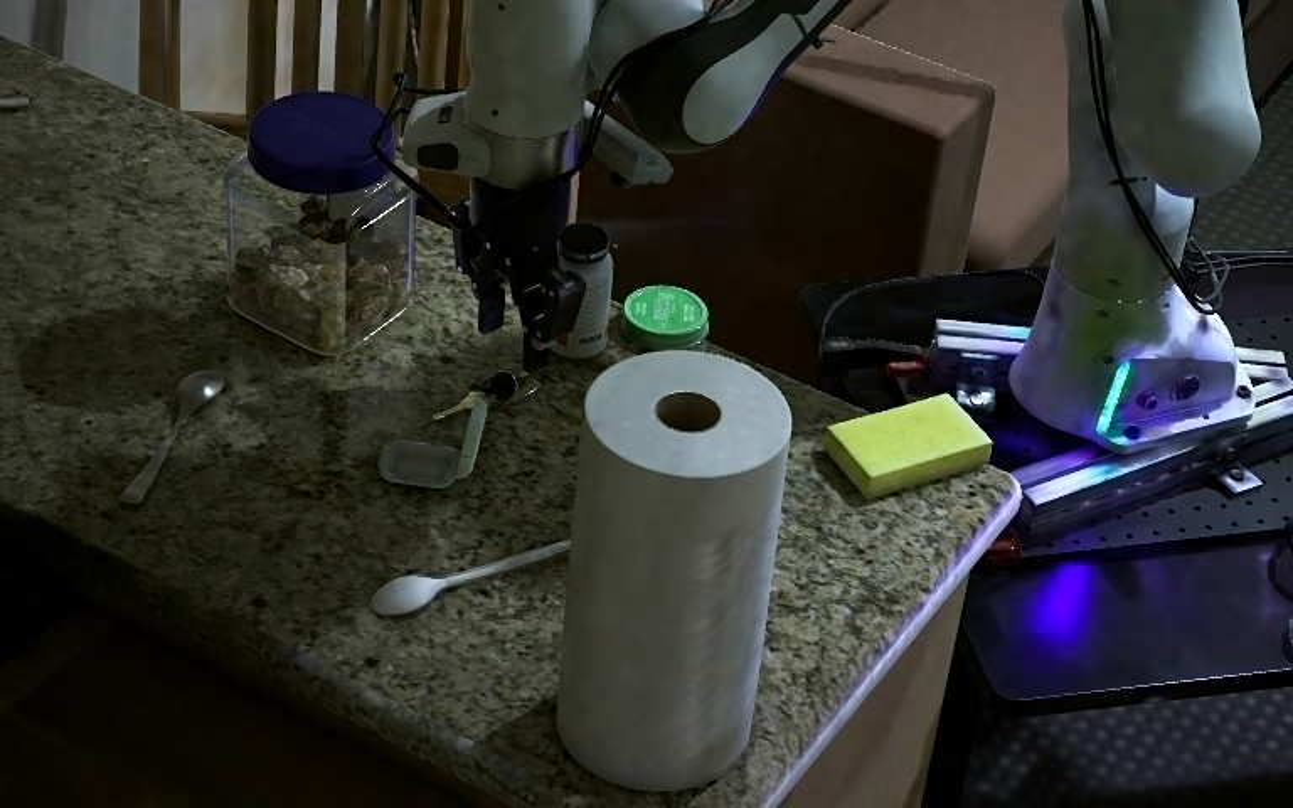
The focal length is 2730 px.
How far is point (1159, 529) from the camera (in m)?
2.44
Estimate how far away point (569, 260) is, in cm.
216.3
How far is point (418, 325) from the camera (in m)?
2.24
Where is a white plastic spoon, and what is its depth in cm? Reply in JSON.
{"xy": [406, 588], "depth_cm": 197.0}
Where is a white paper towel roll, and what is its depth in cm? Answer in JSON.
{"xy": [675, 514], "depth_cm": 169.6}
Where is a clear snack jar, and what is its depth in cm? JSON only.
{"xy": [295, 273], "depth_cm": 215.3}
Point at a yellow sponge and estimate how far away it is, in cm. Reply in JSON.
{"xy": [884, 465], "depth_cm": 210.7}
